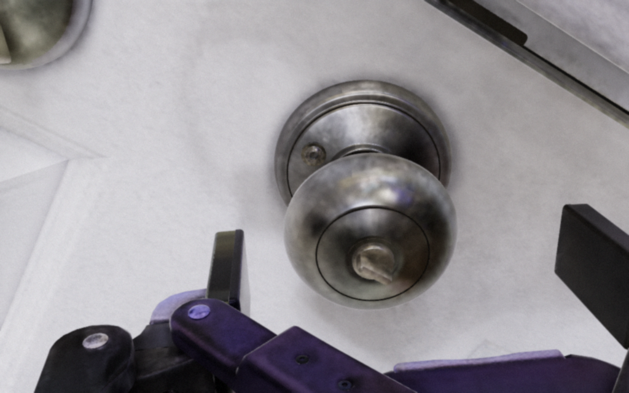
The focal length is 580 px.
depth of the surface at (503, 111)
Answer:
roughly 20.9cm
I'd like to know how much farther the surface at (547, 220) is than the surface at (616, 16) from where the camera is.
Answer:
roughly 5.6cm
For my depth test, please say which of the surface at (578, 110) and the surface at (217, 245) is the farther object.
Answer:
the surface at (578, 110)
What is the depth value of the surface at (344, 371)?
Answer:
roughly 8.7cm
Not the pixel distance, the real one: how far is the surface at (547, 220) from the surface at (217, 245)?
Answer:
roughly 14.5cm
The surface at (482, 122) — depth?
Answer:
roughly 21.1cm
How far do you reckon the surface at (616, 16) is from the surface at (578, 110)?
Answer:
roughly 4.1cm
